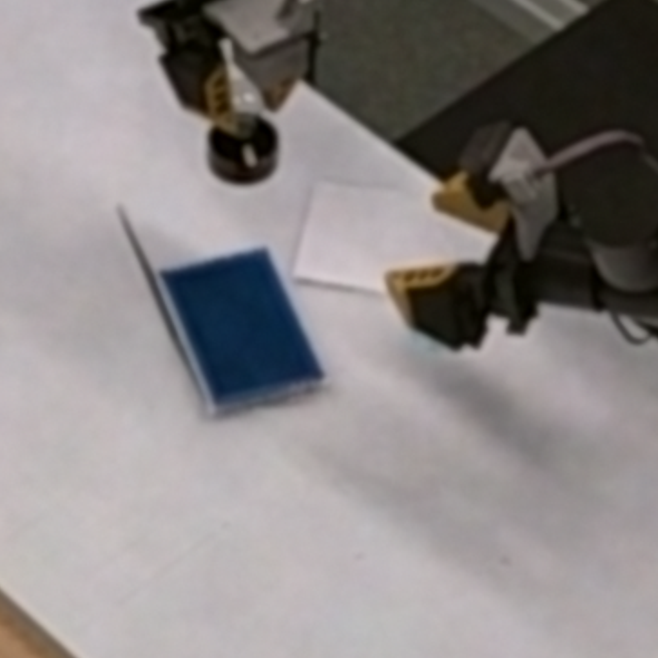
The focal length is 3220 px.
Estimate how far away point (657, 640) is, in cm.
213.0
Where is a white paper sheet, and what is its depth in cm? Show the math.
Location: (368, 243)
Opposite edges: (304, 227), (456, 252)
Apparent span = sqrt((456 - 304)^2 + (252 - 227)^2) = 154 px
Actual span ≈ 11.5 cm
Depth = focal length * actual span / apparent span = 3220 * 11.5 / 154 = 240.5 cm
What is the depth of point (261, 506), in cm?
220.7
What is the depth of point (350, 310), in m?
2.35
